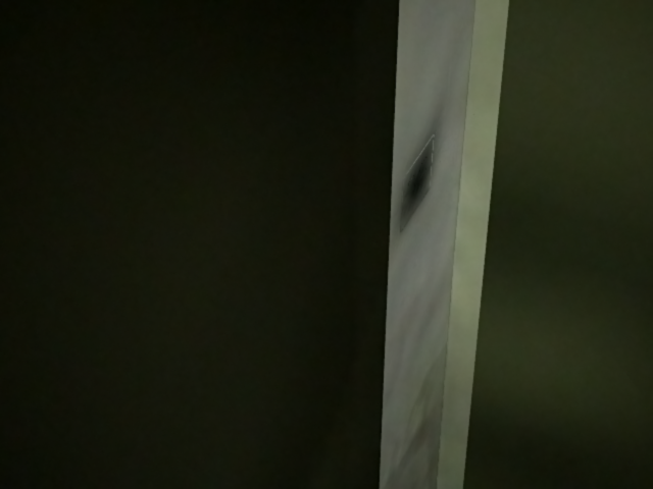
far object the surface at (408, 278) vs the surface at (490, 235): The surface at (408, 278).
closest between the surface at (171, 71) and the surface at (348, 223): The surface at (171, 71).
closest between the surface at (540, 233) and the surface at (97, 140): The surface at (97, 140).
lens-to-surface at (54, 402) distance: 1.6 m.
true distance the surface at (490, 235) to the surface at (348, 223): 0.2 m.
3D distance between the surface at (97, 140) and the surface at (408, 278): 1.6 m.
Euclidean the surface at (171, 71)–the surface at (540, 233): 0.8 m.
